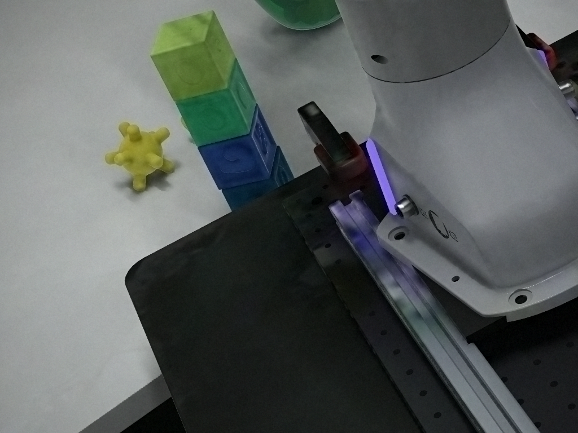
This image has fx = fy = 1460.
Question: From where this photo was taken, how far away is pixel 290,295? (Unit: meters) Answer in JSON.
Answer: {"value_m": 1.16}

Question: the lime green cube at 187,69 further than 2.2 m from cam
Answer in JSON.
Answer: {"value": false}

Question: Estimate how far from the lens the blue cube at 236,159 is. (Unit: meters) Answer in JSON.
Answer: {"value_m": 1.38}

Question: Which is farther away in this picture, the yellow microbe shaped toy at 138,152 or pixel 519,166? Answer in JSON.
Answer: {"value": "yellow microbe shaped toy at 138,152"}

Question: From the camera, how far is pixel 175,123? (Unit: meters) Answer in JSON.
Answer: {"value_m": 1.65}

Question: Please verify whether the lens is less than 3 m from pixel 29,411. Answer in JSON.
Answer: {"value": true}

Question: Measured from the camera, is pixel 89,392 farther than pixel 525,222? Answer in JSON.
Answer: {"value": true}

